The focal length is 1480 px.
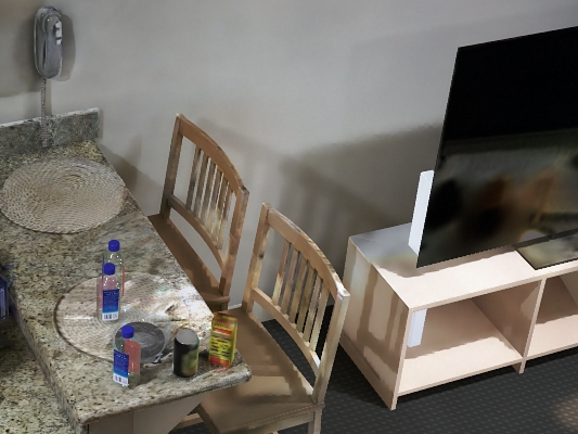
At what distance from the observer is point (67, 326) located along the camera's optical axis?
3.951m

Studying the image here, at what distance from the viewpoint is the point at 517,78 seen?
475.6 cm

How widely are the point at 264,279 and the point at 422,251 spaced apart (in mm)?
705

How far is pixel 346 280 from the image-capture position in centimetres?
535.3

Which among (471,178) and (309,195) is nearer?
(471,178)

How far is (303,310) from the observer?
4293mm

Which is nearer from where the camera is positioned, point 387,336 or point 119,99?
point 119,99

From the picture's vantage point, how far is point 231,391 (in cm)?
423.9

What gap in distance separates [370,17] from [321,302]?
121.7cm

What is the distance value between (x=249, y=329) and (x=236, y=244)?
0.851ft

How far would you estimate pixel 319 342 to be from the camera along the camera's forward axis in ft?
18.057

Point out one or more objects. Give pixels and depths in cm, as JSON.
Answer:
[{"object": "round woven placemat", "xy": [58, 193], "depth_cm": 444.1}, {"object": "black canister", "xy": [183, 357], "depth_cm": 378.1}, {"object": "wooden chair", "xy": [274, 378], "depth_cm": 430.1}]

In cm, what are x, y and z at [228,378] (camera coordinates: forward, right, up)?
(385.4, -15.9, -42.0)

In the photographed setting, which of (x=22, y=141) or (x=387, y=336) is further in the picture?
(x=387, y=336)

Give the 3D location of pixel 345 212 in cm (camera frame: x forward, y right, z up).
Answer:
(544.0, 20.8, 1.8)

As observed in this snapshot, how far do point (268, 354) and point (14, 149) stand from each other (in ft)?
3.367

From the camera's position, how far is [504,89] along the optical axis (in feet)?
15.604

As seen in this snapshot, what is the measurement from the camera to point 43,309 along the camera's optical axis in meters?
4.003
